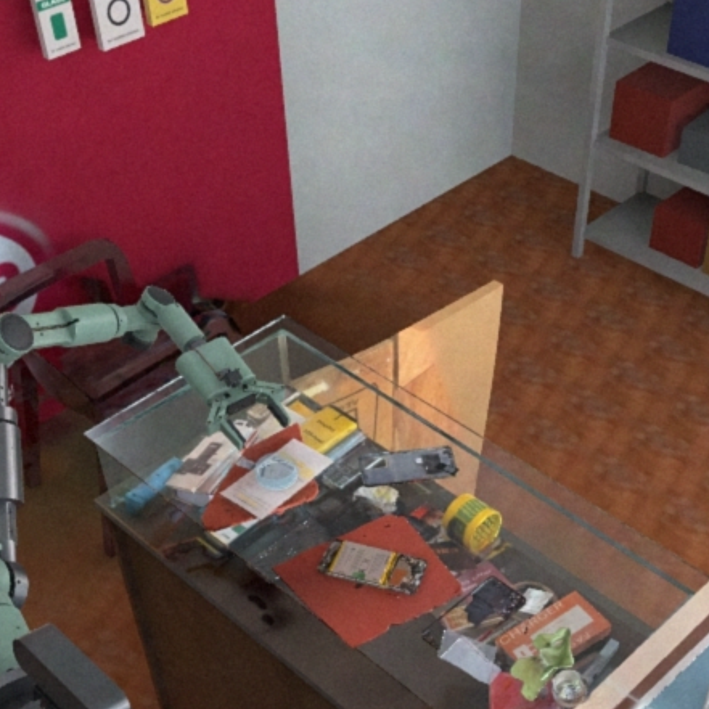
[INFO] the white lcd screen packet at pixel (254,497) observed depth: 1.84 m
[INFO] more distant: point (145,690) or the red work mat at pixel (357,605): point (145,690)
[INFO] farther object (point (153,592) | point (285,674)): point (153,592)
